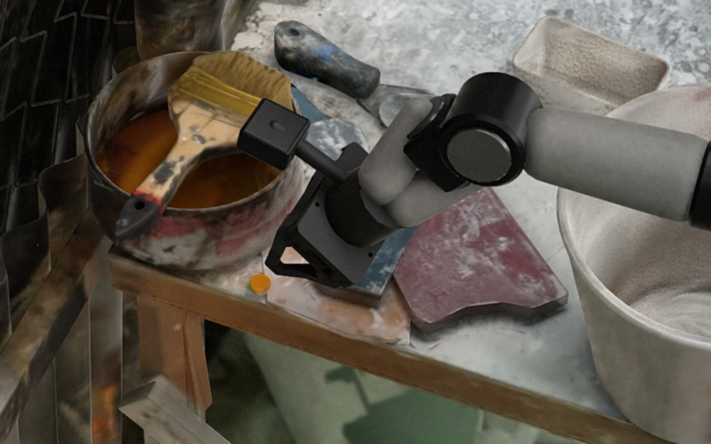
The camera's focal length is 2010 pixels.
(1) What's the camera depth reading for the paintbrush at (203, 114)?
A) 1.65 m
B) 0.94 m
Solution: A
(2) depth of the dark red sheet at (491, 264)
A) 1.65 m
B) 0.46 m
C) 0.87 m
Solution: A
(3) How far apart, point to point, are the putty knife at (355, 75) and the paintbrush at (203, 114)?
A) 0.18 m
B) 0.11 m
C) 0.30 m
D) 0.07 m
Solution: A
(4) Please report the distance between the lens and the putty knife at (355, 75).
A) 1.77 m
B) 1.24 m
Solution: A
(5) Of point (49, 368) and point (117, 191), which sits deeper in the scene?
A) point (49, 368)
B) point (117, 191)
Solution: A
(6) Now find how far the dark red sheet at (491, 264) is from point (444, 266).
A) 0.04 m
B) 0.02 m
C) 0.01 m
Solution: A
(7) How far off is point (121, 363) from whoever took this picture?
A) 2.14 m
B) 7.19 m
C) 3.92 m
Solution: A
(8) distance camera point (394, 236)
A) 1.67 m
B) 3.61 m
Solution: A
